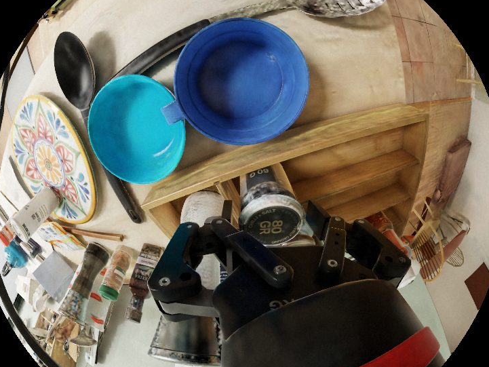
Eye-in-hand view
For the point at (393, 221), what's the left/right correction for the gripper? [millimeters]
243 mm to the right.
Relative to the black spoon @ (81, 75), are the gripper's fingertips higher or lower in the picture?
Lower.
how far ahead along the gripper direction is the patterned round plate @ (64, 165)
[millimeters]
Roughly 52 mm.
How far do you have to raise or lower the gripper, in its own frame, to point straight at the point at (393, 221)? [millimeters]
59 mm down.
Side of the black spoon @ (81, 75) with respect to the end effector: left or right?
Left.
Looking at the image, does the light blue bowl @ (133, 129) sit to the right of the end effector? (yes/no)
No.
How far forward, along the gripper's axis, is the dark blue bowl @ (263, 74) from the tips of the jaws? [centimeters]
Roughly 3.1 cm.
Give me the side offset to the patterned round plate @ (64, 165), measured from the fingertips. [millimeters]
314 mm to the left.
